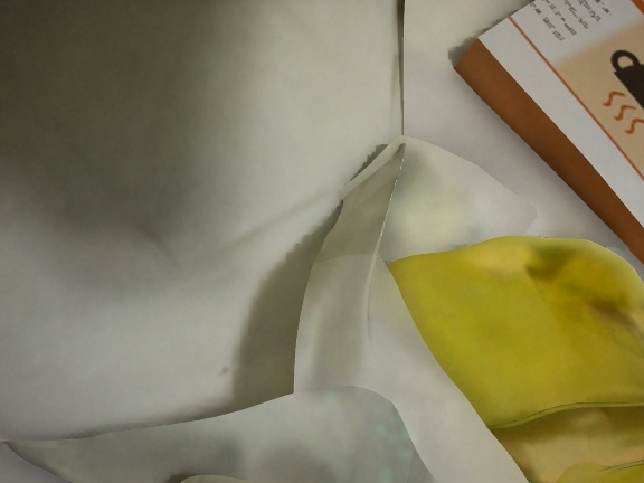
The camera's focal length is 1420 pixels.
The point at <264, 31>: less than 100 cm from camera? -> Yes.
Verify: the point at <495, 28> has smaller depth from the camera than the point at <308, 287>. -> No.
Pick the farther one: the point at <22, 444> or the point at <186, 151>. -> point at <186, 151>
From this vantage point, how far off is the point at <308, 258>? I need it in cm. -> 52.9
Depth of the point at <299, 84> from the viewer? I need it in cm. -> 57.1
